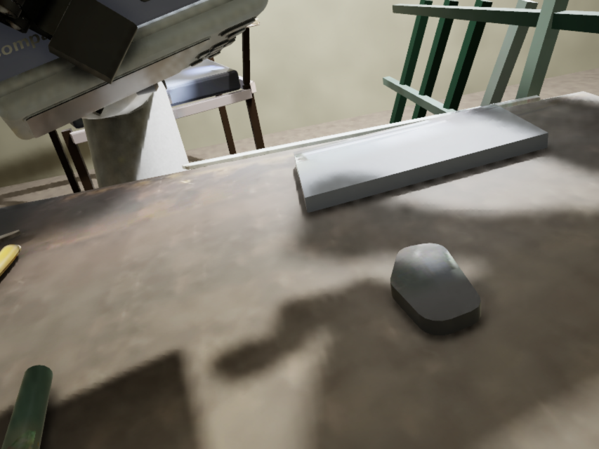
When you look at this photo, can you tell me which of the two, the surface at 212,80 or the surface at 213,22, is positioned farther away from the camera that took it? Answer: the surface at 212,80
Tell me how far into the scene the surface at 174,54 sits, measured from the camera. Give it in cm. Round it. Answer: 16 centimeters
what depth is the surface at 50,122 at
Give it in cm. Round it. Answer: 17 centimeters
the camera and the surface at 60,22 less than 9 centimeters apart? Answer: no
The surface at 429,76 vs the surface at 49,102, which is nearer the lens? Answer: the surface at 49,102
